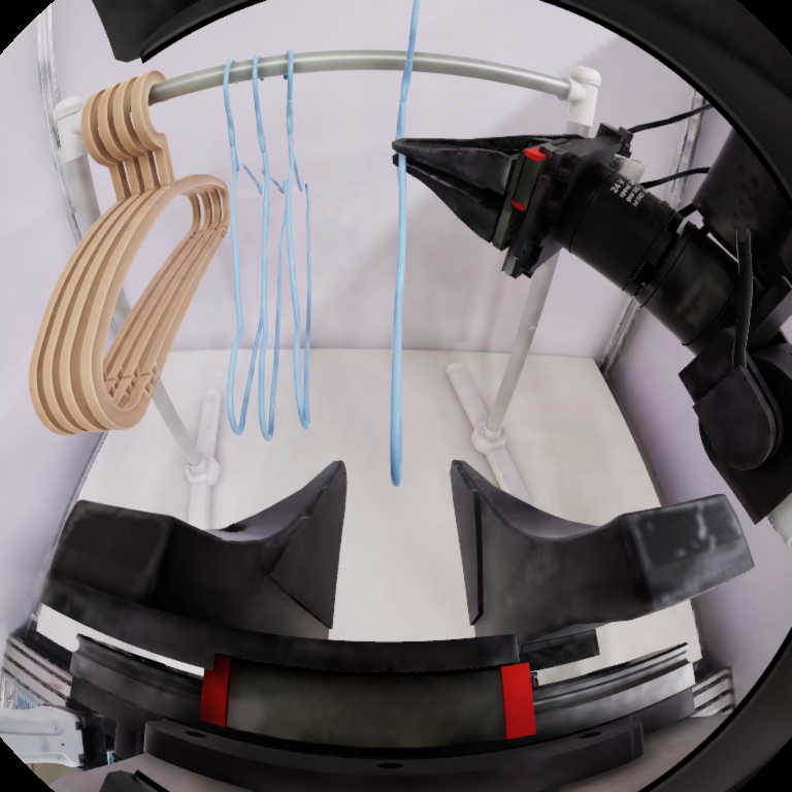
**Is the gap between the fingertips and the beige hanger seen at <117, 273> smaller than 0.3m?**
yes

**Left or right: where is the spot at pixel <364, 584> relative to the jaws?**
left

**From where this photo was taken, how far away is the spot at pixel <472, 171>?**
about 0.150m

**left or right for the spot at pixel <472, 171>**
right

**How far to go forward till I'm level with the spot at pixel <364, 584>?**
about 0.046m

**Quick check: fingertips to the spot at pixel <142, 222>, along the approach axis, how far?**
about 0.150m

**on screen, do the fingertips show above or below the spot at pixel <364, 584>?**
above

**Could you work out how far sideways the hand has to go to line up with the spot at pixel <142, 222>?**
0.187m left

